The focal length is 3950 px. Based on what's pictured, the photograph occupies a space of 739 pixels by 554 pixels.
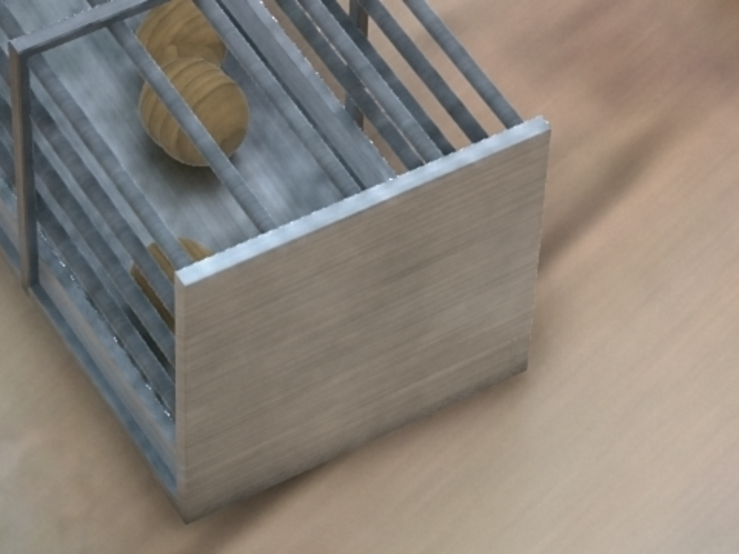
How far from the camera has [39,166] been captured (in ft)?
1.864

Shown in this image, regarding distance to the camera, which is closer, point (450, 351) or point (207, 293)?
point (207, 293)

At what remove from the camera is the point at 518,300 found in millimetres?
571

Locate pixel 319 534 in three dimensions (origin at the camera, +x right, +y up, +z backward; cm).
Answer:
(-0.7, -3.7, -56.6)

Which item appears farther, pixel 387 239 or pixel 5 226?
pixel 5 226

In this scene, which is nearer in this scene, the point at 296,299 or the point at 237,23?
the point at 296,299

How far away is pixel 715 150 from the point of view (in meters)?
0.616

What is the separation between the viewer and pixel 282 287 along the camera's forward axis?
53.7 cm

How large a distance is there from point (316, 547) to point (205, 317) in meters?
0.049

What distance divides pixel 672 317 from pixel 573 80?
50 mm

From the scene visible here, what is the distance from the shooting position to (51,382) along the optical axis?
1.911ft

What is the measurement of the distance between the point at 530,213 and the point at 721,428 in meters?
0.049

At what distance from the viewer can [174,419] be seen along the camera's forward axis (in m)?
0.574

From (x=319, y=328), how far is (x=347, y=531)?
3.5 centimetres

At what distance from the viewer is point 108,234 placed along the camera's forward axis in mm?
596

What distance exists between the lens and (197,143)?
0.543m

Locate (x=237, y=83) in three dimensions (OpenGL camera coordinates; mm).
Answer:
(-21, 30, -617)
